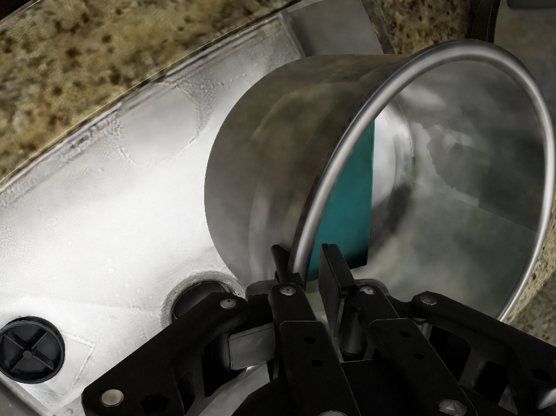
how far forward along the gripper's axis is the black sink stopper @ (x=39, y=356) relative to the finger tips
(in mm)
186 millimetres
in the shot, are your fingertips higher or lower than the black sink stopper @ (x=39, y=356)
higher
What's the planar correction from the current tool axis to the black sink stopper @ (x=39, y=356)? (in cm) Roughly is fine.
left: 25 centimetres and down: 21 centimetres
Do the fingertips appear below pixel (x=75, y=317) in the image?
no
